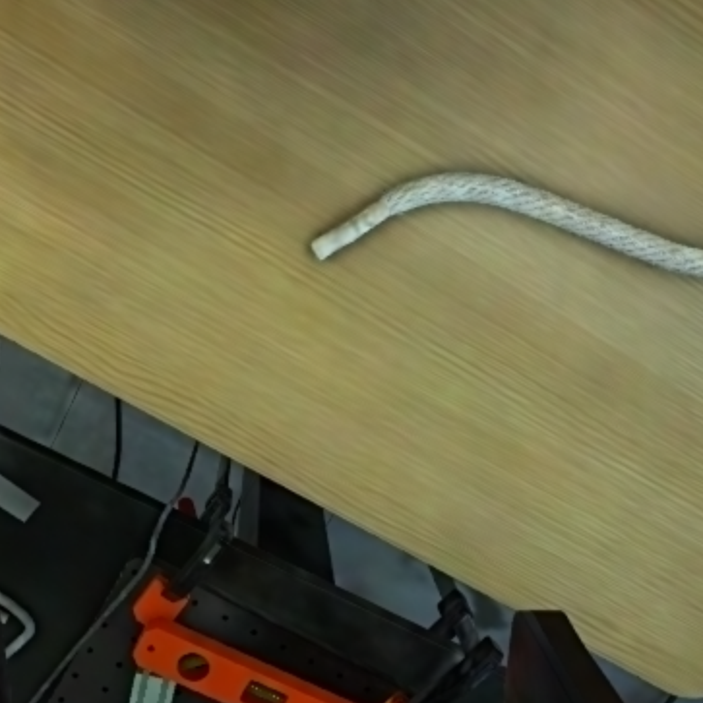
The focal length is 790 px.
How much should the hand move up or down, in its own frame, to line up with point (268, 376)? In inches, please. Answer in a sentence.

The up/down offset of point (268, 376) from the tool axis, in the gripper's frame, is 3.3 inches down.

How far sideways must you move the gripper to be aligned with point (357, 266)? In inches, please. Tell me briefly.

Best guess: 2.4 inches to the right.

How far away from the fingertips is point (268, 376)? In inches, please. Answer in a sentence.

The fingertips are 17.5 inches from point (268, 376).

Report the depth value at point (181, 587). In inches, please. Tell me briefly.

21.8 inches.

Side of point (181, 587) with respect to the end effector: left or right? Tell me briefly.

Left, judging by the image.

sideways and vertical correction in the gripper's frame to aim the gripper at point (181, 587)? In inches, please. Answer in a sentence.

The gripper should go 2.5 inches to the left and 8.4 inches down.

